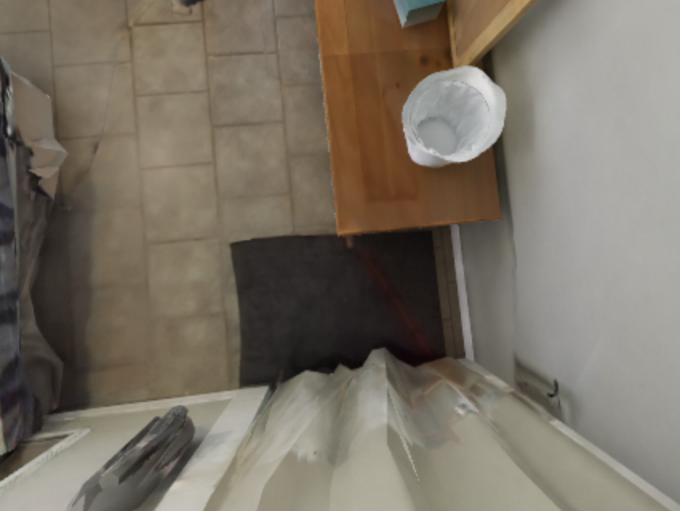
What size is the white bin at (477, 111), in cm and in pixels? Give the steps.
Real size ≈ 25.6 cm
Opposite edges: (403, 126), (505, 104)
Apparent size = √((505 - 403)² + (126 - 104)²) = 104 px
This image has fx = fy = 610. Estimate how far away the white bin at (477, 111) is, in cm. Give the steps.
Depth = focal length · real size / apparent size = 610 · 25.6 / 104 = 150.2 cm
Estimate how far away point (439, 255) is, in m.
2.63
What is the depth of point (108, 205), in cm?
249.0
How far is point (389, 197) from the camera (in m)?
1.75
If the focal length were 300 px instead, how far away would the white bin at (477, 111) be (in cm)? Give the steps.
Depth = focal length · real size / apparent size = 300 · 25.6 / 104 = 73.8 cm
